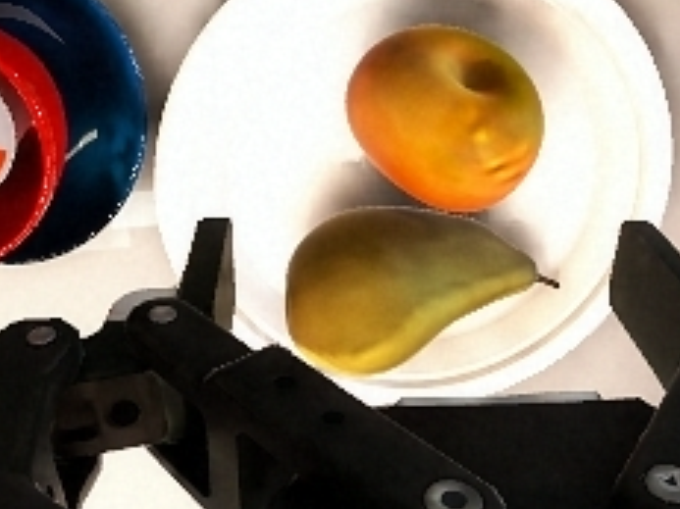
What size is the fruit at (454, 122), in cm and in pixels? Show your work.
True size ≈ 7.1 cm
Endpoints: (376, 44), (517, 185)
Size in pixels = √((517 - 376)² + (185 - 44)²) = 199 px
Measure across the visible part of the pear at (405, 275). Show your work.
True size ≈ 5.8 cm
Endpoints: (371, 206), (436, 335)
Size in pixels = √((436 - 371)² + (335 - 206)²) = 144 px
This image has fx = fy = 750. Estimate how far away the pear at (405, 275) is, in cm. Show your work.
Distance from the camera = focal length · true size / size in pixels = 750 · 5.8 / 144 = 30.2 cm
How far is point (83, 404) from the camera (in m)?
0.109
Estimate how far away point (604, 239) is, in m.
0.324
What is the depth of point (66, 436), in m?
0.110
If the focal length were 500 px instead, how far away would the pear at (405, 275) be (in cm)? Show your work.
Distance from the camera = focal length · true size / size in pixels = 500 · 5.8 / 144 = 20.1 cm
